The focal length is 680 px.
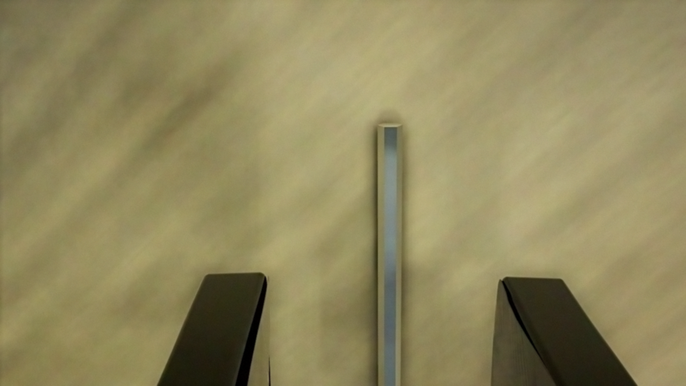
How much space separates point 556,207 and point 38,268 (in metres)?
0.08

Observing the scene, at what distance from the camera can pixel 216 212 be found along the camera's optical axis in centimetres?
9.8

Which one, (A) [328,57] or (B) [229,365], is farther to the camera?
(A) [328,57]

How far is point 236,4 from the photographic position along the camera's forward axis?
0.295 feet

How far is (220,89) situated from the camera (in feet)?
0.30

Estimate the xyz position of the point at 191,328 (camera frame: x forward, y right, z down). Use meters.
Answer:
(0.065, -0.014, 0.013)

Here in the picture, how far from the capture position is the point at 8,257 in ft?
0.33

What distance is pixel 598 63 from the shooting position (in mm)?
91

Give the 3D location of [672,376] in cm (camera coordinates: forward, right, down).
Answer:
(10.4, 5.0, 2.8)

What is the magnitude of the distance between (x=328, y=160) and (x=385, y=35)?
0.74 inches

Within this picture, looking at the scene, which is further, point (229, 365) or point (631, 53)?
point (631, 53)

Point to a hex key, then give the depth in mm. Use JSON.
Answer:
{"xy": [393, 207], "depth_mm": 94}

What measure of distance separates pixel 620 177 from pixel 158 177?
0.214 feet

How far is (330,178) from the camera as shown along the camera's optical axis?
3.79 inches

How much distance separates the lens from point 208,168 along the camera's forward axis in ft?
0.32

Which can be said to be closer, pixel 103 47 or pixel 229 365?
pixel 229 365

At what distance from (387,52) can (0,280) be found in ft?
0.22

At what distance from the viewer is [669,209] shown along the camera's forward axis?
9.7cm
